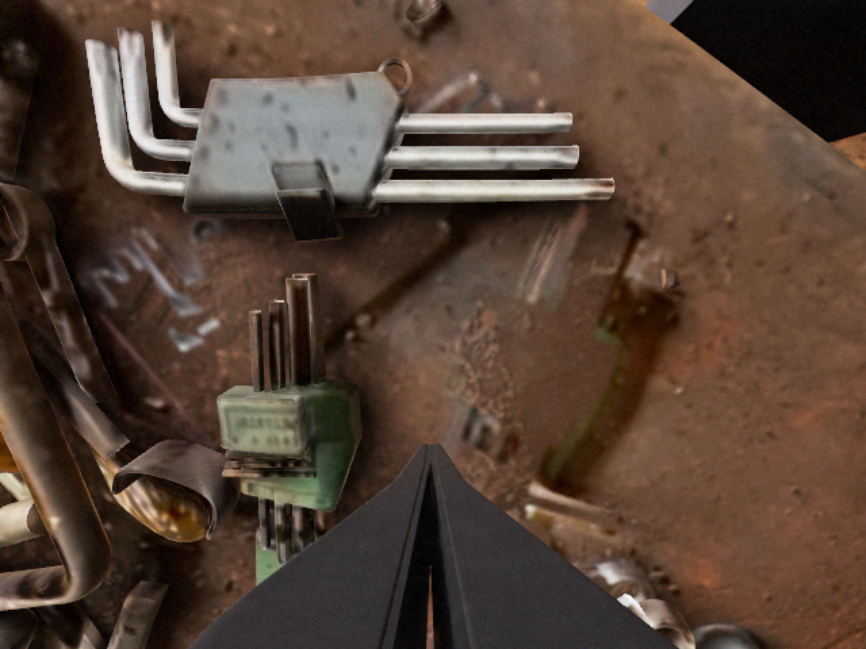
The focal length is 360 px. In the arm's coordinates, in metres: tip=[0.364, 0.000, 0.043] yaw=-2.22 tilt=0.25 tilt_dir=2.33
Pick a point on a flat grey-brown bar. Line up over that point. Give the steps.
Flat grey-brown bar: pixel (138, 613)
Going straight down, the gripper lands at: (436, 403)
Gap right in the picture ≈ -0.127 m
Gap up in the picture ≈ -0.090 m
Picture right, in the arm's axes = (cos(yaw), sin(yaw)) = (cos(-2.22), sin(-2.22)) = (-0.605, -0.797)
Picture up, in the arm's axes = (-sin(yaw), cos(yaw)) = (0.797, -0.605)
Move = gap right · picture right + gap up · picture up = -0.127 · (-0.605, -0.797) + (-0.090) · (0.797, -0.605) = (0.005, 0.156) m
Target = tip + move = (0.364, 0.000) + (0.005, 0.156) = (0.369, 0.156) m
Length of the move = √(0.005² + 0.156²) = 0.156 m
Lined up already (within 0.02 m)? 0.156 ≥ 0.02, so no
